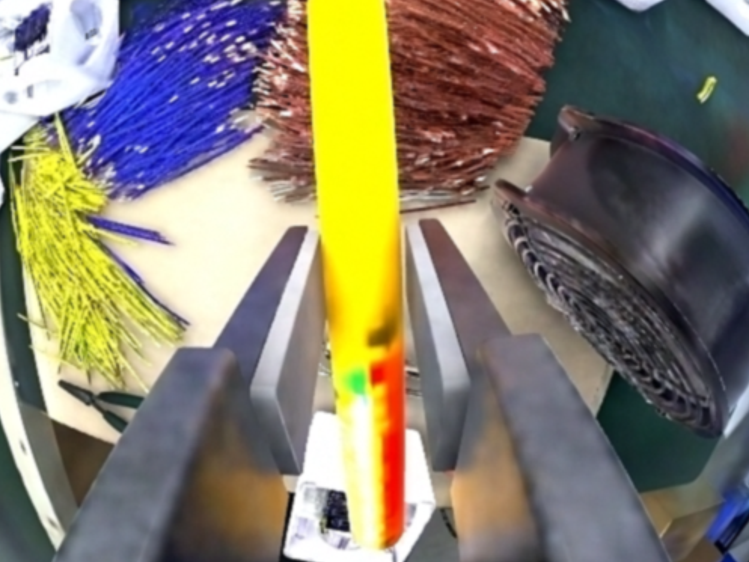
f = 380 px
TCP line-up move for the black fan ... Right by 10.2 centimetres / up by 0.3 centimetres
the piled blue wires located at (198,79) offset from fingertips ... Left by 10.1 centimetres / up by 5.2 centimetres / forward by 14.7 centimetres
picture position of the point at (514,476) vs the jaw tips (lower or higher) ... Lower
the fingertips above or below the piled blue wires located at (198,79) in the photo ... Below
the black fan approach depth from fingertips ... 0.7 centimetres
